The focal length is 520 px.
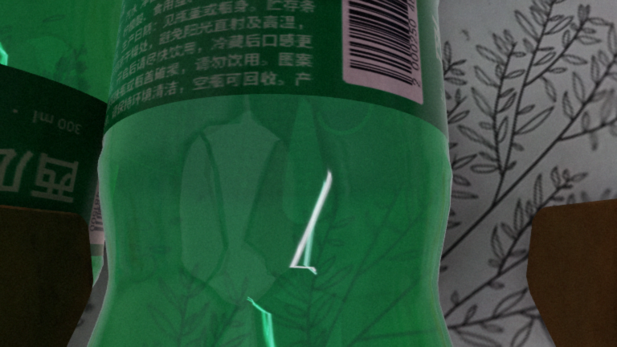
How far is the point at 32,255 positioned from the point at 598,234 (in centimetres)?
7.7

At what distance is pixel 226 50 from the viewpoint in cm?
7.0

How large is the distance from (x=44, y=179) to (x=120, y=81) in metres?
0.027

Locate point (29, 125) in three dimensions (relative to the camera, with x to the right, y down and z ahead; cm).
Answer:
(-4.9, -0.8, 9.1)

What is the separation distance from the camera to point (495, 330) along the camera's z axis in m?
0.118

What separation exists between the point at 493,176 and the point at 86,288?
0.300 feet

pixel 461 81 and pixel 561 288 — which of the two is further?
pixel 461 81

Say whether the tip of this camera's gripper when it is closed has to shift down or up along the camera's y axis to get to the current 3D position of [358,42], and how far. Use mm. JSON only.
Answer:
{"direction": "up", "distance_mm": 32}

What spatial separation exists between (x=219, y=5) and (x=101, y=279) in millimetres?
90

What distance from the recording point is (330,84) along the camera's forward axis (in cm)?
6.9

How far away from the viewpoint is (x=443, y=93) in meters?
0.088

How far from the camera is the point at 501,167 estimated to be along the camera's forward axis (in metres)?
0.124

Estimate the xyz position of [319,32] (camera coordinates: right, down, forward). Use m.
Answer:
(0.001, -0.019, 0.071)

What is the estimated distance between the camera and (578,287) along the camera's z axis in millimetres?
74

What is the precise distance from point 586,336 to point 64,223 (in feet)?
0.258

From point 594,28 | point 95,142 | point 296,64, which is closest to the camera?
point 296,64

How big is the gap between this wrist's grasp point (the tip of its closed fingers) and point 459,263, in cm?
4.7

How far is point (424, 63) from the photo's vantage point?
0.081 m

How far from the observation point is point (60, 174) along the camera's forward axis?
0.316ft

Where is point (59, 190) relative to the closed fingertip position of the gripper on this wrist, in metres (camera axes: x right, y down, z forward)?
(-0.046, -0.011, 0.005)

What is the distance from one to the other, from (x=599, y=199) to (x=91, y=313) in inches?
4.98

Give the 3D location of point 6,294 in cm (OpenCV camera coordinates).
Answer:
(-3.8, 1.5, 6.6)

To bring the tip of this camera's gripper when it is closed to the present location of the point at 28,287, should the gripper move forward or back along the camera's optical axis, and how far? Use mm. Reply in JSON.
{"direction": "back", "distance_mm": 20}

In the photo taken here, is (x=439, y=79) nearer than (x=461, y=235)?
Yes

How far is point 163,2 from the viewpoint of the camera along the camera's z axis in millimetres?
77

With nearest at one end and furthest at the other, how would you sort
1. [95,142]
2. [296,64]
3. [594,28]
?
[296,64] < [95,142] < [594,28]

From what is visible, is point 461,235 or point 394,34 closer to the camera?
point 394,34
